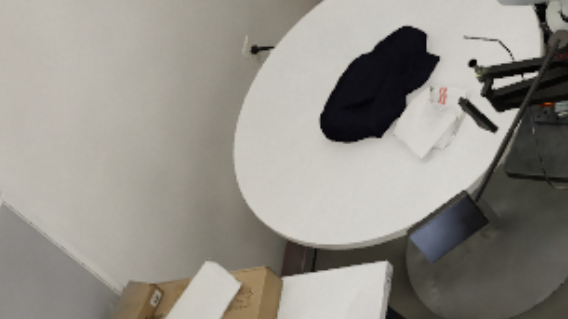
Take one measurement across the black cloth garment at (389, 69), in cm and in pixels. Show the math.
Physical size ≈ 37.2 cm
Edge pixels: (335, 141), (420, 30)
Apparent size = sqrt((420 - 335)^2 + (141 - 30)^2) = 140 px
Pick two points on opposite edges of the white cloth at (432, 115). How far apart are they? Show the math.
Physical size ≈ 14.4 cm
Edge pixels: (411, 101), (457, 132)
Apparent size = sqrt((457 - 411)^2 + (132 - 101)^2) = 55 px
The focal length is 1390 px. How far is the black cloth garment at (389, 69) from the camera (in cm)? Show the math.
Depth = focal length * physical size / apparent size = 1390 * 37.2 / 140 = 369.3 cm
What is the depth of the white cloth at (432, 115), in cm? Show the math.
Depth = focal length * physical size / apparent size = 1390 * 14.4 / 55 = 363.9 cm
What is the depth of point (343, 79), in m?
3.62
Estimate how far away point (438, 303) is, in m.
4.09
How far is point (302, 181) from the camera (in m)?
3.60
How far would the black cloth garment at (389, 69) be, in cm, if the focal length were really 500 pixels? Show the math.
Depth = focal length * physical size / apparent size = 500 * 37.2 / 140 = 132.9 cm
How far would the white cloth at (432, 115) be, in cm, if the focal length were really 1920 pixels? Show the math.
Depth = focal length * physical size / apparent size = 1920 * 14.4 / 55 = 502.7 cm
